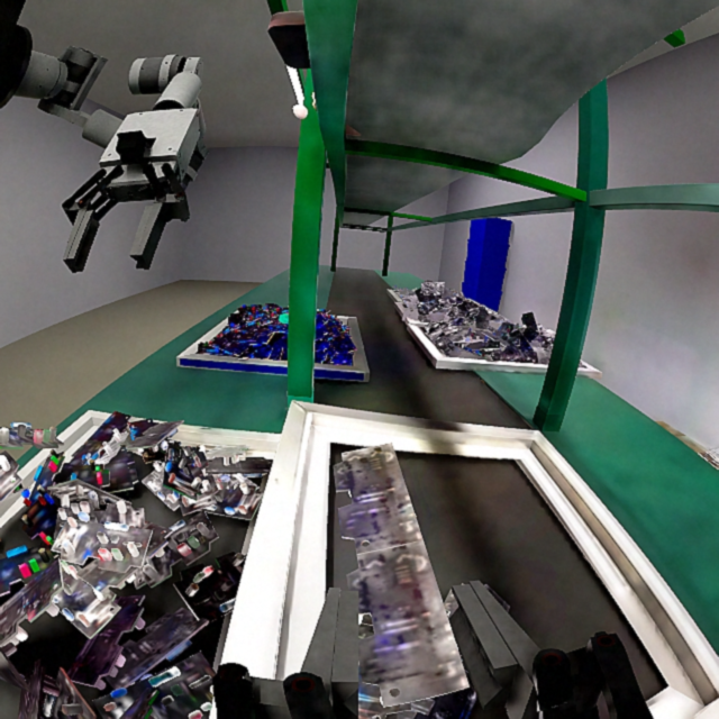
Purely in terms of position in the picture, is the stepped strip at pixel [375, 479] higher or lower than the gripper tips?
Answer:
higher
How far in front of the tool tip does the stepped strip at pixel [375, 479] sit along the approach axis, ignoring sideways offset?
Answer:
7.1 cm
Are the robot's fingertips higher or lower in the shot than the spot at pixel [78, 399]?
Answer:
lower
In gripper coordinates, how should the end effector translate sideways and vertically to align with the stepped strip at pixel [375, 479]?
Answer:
left: 1.0 cm, up: 4.3 cm
